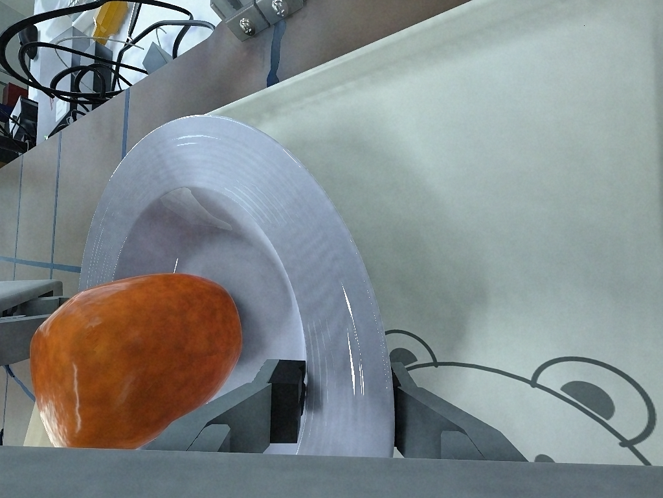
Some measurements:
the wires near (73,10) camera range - 10.4 inches
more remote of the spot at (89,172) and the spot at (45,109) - the spot at (45,109)
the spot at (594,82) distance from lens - 3.4 inches
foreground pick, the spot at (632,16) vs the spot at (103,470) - the spot at (103,470)
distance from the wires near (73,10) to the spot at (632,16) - 20.8 inches
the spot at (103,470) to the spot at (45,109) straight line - 40.7 inches
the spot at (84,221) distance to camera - 12.1 inches
